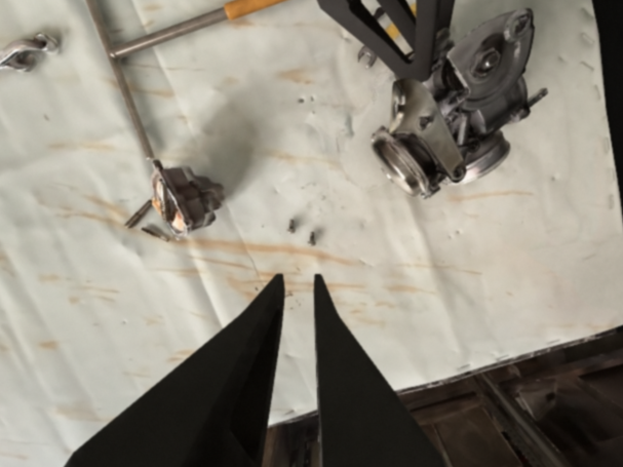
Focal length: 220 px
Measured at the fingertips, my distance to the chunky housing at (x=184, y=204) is 13.5 cm.
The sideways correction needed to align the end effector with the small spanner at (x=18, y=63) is 27.4 cm left.
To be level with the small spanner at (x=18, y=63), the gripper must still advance 18.1 cm.
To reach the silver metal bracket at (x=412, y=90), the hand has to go right.
